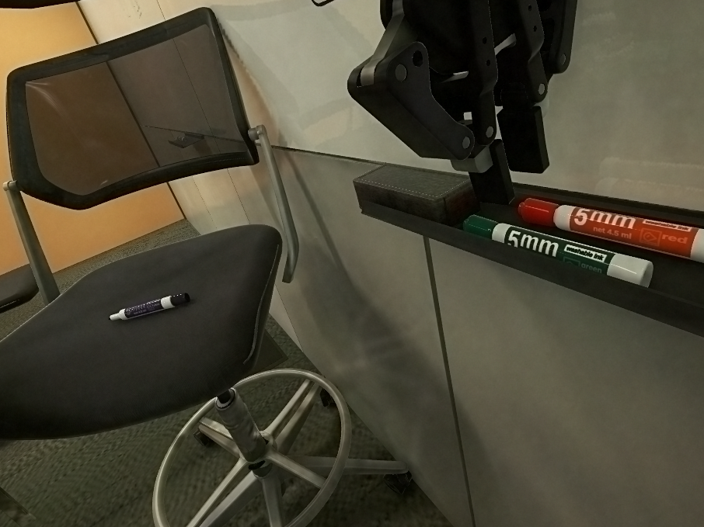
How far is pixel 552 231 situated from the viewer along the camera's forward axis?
275 millimetres

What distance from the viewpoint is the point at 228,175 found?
1217 millimetres

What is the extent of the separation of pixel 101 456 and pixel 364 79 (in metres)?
1.709

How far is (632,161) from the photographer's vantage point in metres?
0.239

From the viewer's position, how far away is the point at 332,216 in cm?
66.8

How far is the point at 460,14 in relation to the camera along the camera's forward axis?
5.96 inches

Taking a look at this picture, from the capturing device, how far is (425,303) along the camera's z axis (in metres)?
0.536

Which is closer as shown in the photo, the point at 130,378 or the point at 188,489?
the point at 130,378

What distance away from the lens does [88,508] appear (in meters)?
1.198

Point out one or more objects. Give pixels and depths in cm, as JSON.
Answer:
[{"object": "red marker", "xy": [698, 238], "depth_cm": 20.3}, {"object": "purple marker", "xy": [151, 304], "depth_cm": 59.1}, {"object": "black office chair", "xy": [173, 363], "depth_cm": 47.7}, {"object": "green marker", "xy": [609, 258], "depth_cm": 20.5}]

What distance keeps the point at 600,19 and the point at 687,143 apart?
3.33 inches

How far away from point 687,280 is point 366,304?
0.549 meters

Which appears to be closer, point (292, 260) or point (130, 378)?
point (130, 378)

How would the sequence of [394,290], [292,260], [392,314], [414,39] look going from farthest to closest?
[292,260], [392,314], [394,290], [414,39]

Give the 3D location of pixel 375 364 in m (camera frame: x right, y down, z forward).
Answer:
(0.052, 0.225, 0.849)

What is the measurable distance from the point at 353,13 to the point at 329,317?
0.730 m

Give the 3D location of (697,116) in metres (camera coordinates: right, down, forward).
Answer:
(0.182, -0.078, 0.203)

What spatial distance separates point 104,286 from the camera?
2.453 feet
